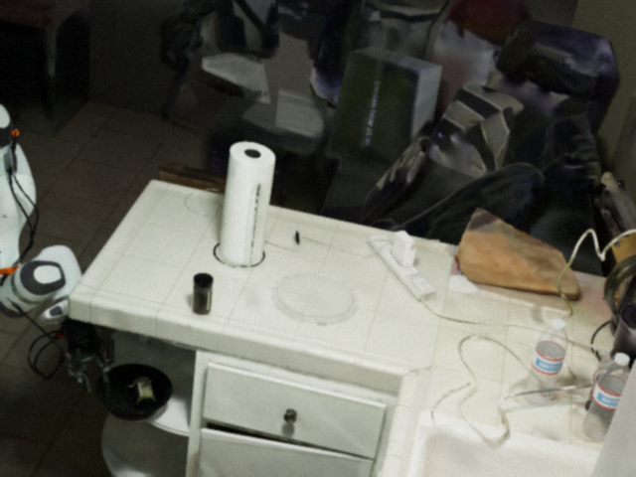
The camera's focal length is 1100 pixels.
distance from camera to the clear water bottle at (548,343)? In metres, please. Roughly 2.26 m from the viewpoint.
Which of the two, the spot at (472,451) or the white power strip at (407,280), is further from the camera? The white power strip at (407,280) is deeper.
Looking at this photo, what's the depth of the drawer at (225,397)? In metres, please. It's about 2.50 m away.
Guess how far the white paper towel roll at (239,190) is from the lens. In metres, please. About 2.53 m from the camera.
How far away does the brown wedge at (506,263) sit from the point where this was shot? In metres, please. The camera is 2.68 m from the brown wedge at (506,263).
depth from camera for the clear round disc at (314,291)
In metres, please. Looks like 2.57 m.
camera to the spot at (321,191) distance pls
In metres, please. 4.43 m, roughly.
